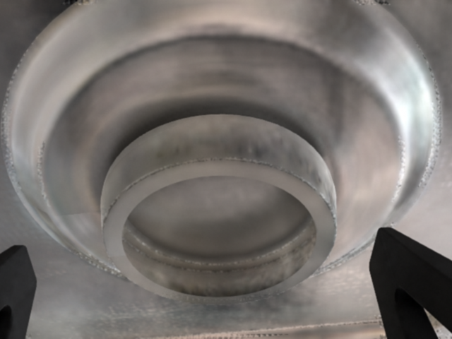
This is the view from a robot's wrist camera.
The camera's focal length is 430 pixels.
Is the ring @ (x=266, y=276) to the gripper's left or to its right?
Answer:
Pretty sure it's right.
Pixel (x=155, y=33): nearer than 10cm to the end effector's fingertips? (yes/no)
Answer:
Yes.
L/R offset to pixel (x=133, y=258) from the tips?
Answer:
From here, 2.1cm left.
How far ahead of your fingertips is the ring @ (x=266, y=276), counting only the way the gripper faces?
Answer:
The ring @ (x=266, y=276) is 1.8cm ahead.
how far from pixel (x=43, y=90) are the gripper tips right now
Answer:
roughly 5.7cm
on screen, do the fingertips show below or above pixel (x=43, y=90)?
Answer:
In the photo, the fingertips are below pixel (x=43, y=90).
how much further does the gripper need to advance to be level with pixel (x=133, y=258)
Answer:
About 1.7cm.
